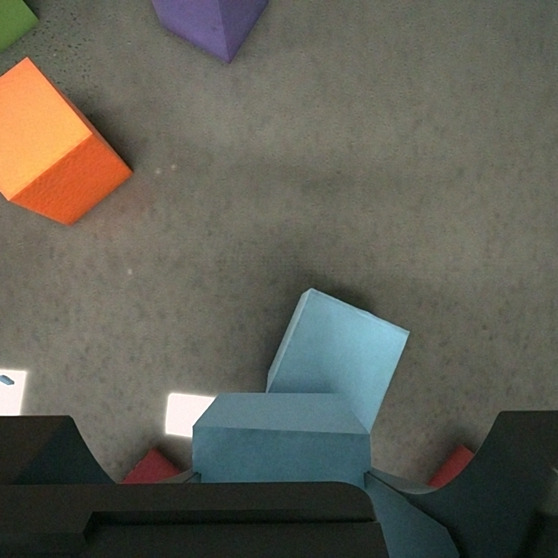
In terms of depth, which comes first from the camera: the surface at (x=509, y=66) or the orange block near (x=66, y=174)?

the orange block near (x=66, y=174)

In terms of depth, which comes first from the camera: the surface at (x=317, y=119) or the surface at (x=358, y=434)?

the surface at (x=358, y=434)

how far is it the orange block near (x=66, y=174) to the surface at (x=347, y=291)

19.7 centimeters

